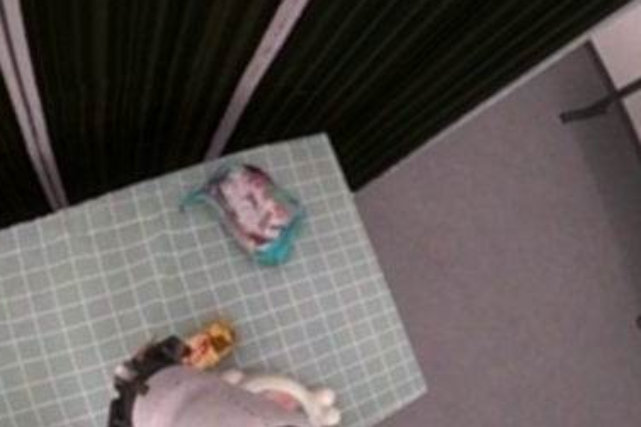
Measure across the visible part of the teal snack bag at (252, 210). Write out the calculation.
Real size ≈ 20.1 cm
Edges: (203, 182), (294, 234)
Size in pixels = sqrt((294 - 203)^2 + (234 - 182)^2) = 105 px
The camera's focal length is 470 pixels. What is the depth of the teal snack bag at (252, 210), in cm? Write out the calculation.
Distance = focal length * real size / size in pixels = 470 * 20.1 / 105 = 90.0 cm
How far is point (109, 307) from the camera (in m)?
0.748
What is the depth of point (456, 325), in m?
1.881
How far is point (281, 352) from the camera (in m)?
0.858
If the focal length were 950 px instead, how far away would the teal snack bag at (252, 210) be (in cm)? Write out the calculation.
Distance = focal length * real size / size in pixels = 950 * 20.1 / 105 = 181.9 cm
